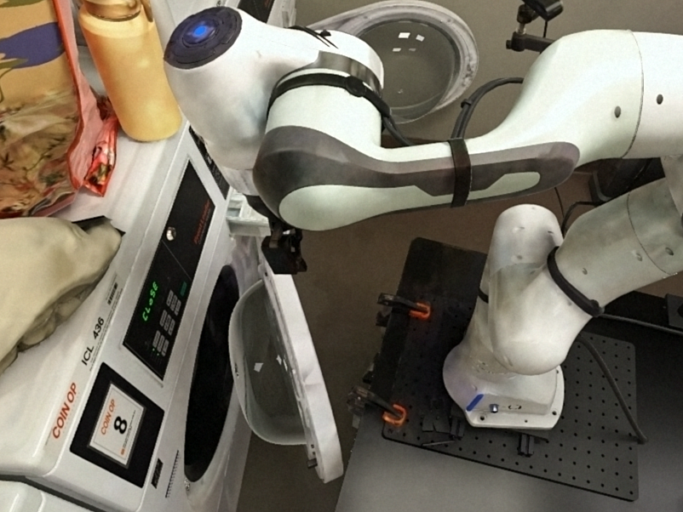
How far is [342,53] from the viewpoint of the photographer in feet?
1.573

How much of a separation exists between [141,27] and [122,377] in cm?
46.2

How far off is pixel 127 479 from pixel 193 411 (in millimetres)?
667

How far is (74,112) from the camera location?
640 millimetres

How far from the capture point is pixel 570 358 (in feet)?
3.729

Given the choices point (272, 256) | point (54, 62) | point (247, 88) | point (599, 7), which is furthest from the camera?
point (599, 7)

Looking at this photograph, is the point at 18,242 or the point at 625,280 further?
the point at 18,242

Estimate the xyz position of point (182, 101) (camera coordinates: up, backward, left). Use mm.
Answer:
(128, -494, 128)

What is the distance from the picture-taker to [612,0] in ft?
5.693

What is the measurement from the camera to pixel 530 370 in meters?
0.734

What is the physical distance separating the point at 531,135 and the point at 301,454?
5.088 ft

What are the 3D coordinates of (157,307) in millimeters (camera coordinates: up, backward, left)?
(-73, -929, 268)

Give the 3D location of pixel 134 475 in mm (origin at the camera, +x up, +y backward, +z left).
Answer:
(-297, -880, 276)

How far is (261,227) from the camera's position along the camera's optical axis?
123.2 centimetres

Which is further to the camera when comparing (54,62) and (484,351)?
(484,351)

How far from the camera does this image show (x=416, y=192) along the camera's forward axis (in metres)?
0.453

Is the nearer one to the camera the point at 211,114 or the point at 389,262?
the point at 211,114

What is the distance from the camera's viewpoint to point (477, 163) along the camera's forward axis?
17.08 inches

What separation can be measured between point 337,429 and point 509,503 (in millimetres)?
892

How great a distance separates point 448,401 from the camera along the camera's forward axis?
1.095 meters

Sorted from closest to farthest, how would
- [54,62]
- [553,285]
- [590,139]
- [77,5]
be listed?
[590,139]
[54,62]
[553,285]
[77,5]

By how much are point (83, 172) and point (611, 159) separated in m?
1.971

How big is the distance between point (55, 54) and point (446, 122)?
186.8 cm
